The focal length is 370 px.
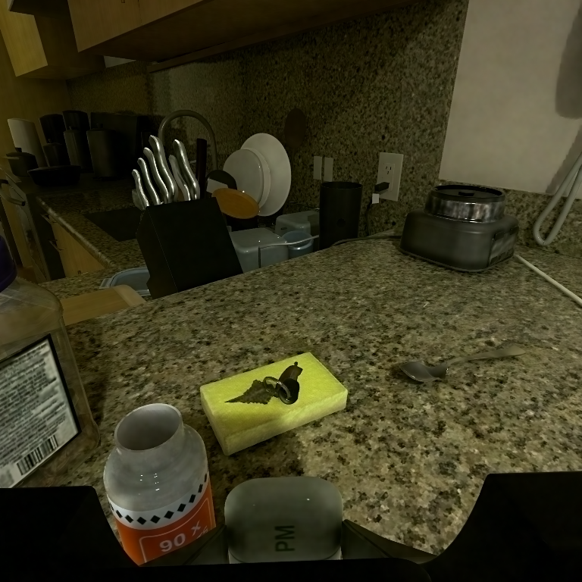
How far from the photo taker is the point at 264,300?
0.529m

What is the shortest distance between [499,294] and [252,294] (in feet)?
1.202

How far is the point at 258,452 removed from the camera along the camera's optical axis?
29.4 cm

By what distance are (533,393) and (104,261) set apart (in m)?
0.992

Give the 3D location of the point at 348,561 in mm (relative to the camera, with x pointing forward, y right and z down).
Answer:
(37, 6, 27)

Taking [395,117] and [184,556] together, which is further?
[395,117]

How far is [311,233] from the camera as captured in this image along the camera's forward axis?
36.89 inches

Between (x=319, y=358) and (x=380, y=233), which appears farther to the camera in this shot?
(x=380, y=233)

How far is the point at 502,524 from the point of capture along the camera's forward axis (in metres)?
0.047

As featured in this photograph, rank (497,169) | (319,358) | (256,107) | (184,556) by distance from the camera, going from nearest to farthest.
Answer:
(184,556) → (319,358) → (497,169) → (256,107)

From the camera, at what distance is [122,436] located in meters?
0.186

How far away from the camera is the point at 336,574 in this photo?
36mm

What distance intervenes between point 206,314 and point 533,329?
0.415 metres

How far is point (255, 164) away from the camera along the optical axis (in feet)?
3.455

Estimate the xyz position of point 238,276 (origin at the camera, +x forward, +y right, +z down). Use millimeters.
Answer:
(604, -86, -23)

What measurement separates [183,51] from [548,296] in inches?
61.08

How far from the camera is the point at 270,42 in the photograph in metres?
1.132
